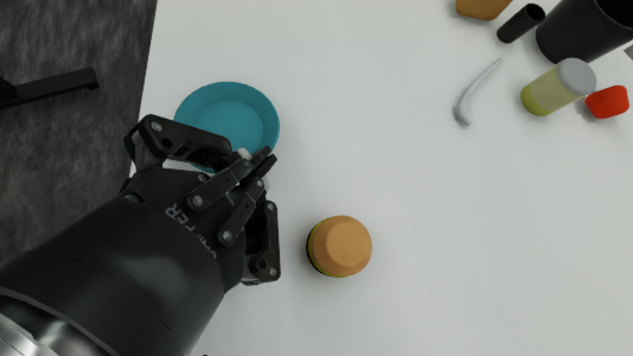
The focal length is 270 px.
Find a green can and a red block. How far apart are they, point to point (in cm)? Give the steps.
Green can: pixel (539, 100), depth ≈ 31.6 cm
Red block: pixel (609, 99), depth ≈ 31.9 cm
Difference across the image ≈ 8.7 cm
Depth difference = 31.9 − 31.6 = 0.3 cm
Distance = √(difference across the image² + depth difference²) = √(8.7² + 0.3²) = 8.7 cm
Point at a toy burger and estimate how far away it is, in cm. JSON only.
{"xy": [332, 248], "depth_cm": 20.4}
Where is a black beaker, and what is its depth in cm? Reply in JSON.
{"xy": [518, 23], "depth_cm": 33.0}
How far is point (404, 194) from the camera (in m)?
0.29
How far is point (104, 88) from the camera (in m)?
1.13
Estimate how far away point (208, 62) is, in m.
0.30
